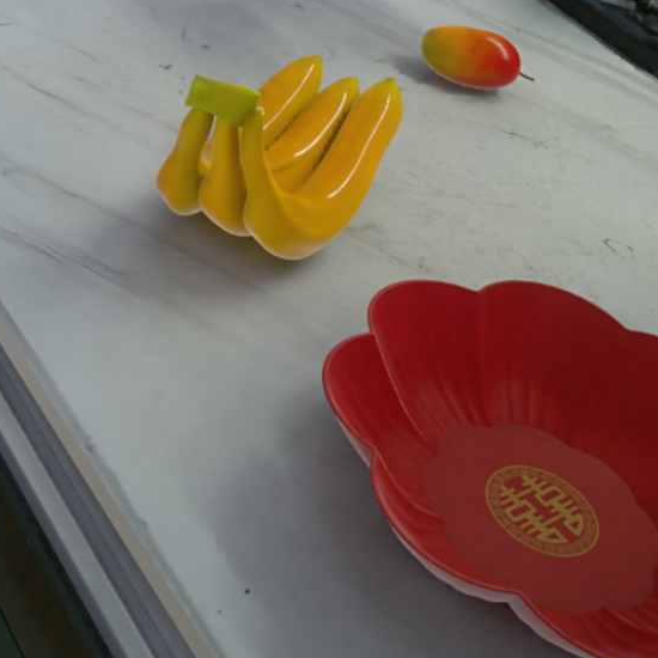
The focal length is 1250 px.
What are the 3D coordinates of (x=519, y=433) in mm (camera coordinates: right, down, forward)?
(101, 55, 672)

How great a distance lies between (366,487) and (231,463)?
2.64 inches

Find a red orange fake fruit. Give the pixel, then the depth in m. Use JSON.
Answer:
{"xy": [501, 60], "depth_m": 0.985}

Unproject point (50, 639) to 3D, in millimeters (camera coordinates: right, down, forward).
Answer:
(-129, 143, 587)

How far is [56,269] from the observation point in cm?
66.9

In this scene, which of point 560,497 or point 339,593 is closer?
point 339,593

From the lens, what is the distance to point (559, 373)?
696mm

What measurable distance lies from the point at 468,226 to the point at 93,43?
0.30 meters

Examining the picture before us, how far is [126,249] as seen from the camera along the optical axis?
70.2 cm

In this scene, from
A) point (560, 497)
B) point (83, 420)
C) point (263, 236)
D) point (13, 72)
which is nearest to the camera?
point (83, 420)

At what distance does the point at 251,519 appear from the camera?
571 millimetres

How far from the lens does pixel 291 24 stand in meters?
1.01

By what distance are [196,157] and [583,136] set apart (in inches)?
16.76

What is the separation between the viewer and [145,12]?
951mm

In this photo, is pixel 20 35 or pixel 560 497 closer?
pixel 560 497

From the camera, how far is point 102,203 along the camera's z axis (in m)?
0.73

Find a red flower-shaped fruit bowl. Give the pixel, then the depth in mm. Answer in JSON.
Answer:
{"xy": [524, 385], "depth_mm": 692}

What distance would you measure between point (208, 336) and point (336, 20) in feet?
1.54

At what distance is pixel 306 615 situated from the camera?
0.54 m
